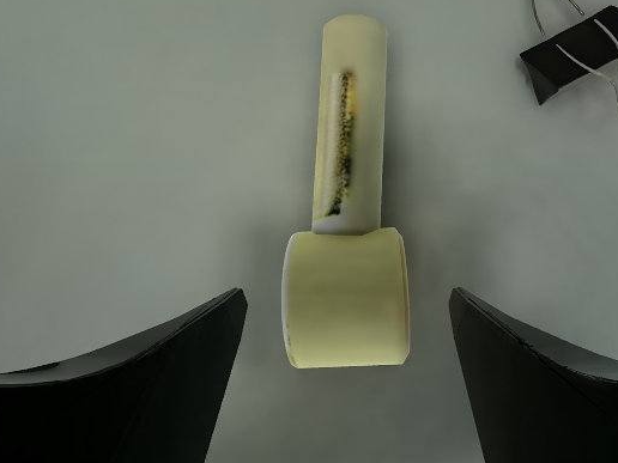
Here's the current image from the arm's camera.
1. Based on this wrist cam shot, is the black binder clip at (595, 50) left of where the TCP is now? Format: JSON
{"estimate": false}
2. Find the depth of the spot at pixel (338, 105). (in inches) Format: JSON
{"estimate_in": 6.7}
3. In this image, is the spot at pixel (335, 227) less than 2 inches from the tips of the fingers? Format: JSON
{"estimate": true}
